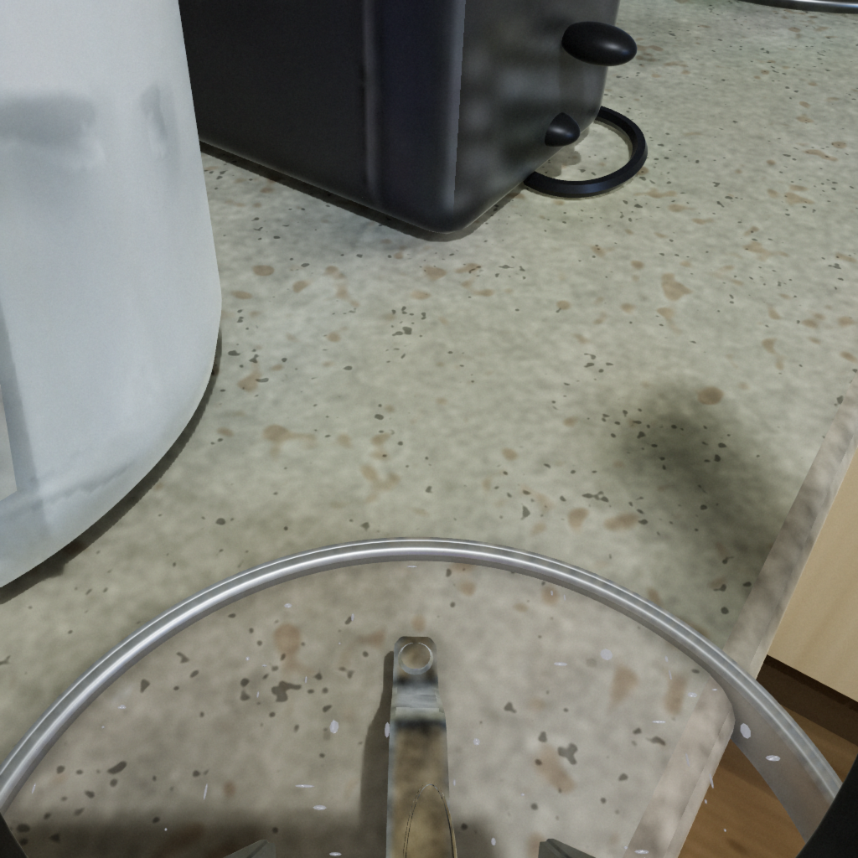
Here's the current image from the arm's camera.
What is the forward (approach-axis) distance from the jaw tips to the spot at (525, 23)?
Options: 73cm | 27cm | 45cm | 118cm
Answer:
27cm
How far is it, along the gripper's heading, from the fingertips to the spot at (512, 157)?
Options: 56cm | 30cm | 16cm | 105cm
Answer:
30cm
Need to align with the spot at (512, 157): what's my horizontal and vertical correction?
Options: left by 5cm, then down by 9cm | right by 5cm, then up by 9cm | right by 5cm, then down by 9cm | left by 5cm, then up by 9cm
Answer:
right by 5cm, then up by 9cm
